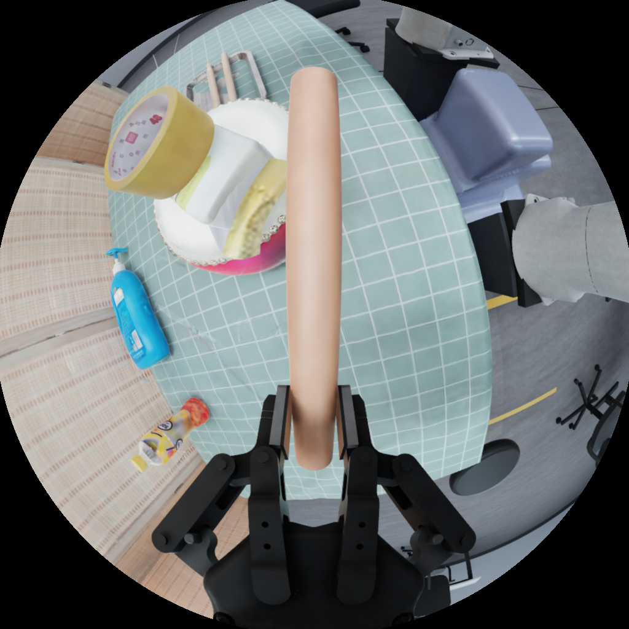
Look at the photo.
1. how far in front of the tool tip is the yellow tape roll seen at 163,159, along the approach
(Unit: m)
approx. 0.076m
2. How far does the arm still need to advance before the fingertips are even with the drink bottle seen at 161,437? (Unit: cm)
approx. 4.5cm
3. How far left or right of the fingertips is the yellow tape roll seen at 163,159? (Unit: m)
0.104m to the left
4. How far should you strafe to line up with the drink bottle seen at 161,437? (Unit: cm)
27.7cm to the left
